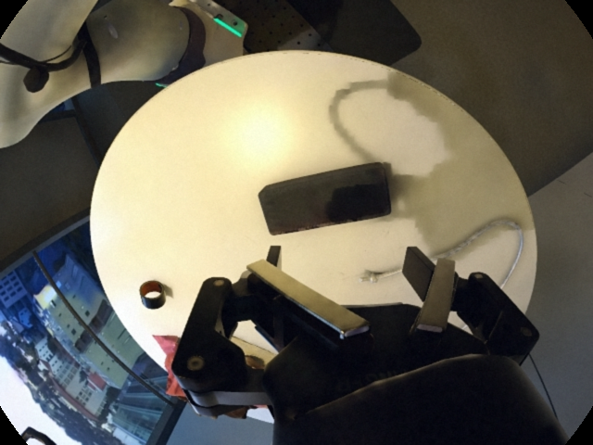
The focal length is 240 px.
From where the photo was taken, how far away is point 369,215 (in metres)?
0.223

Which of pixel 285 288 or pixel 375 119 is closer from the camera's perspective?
pixel 285 288

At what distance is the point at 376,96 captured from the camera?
0.657 feet

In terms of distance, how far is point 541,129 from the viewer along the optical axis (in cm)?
89.3

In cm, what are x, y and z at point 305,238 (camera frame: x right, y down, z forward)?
(1.0, 1.9, 27.8)

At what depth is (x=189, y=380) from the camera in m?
0.054

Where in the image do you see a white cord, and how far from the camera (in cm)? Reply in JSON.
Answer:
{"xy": [475, 235], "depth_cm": 23.1}

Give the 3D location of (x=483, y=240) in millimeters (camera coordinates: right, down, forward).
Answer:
(232, 23, 236)

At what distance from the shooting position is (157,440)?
951 millimetres

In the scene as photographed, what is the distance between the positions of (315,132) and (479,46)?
150.4 cm

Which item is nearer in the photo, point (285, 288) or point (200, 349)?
point (200, 349)

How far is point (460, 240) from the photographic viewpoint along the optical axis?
0.242 m

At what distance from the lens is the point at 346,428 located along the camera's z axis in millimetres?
30

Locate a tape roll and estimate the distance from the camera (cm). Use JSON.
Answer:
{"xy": [158, 299], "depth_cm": 33.8}

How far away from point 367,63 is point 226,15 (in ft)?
1.005

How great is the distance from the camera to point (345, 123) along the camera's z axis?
217 millimetres

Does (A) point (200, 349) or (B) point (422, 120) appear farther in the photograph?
(B) point (422, 120)

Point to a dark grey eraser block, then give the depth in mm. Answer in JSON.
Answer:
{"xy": [289, 197], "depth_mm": 229}

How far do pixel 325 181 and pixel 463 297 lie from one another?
0.151m

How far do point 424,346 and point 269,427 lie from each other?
126.0 centimetres
